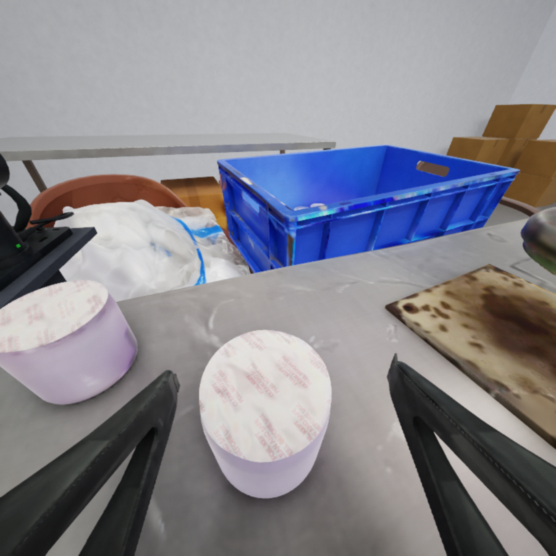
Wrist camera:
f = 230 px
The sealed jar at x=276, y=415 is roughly 5.4 centimetres across.
